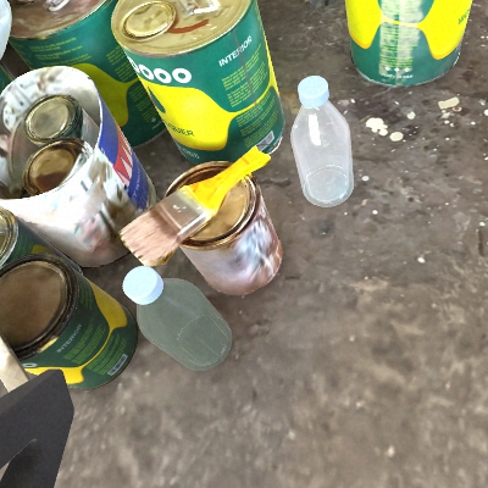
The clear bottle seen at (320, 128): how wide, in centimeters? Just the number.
7

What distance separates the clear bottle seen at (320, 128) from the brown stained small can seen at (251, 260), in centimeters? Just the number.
16

